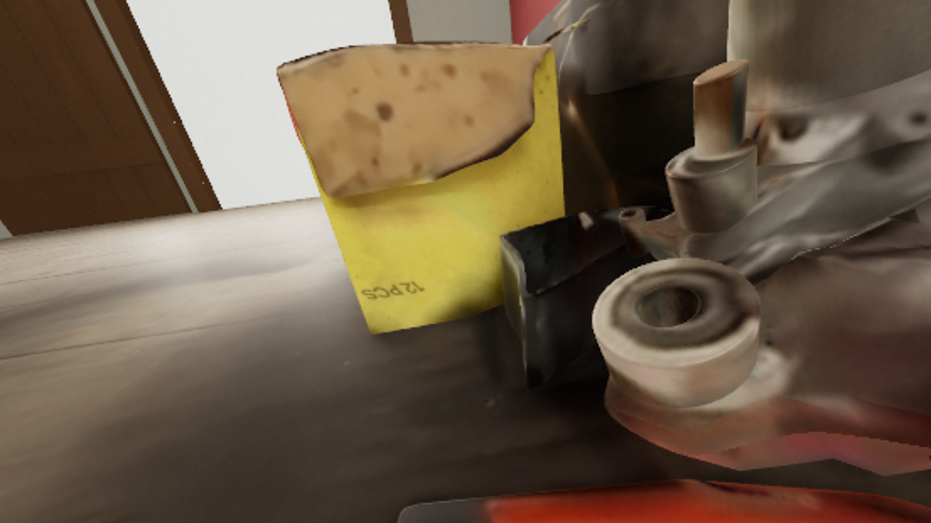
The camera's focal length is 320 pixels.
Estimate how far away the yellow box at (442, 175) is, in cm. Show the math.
Physical size: about 17.2 cm
Edges: (320, 197), (561, 154)
Size in pixels = sqrt((561 - 320)^2 + (197 - 154)^2) = 245 px
Depth = focal length * physical size / size in pixels = 320 * 17.2 / 245 = 22.5 cm
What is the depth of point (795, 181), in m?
0.107
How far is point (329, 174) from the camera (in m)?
0.194
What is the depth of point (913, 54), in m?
0.084
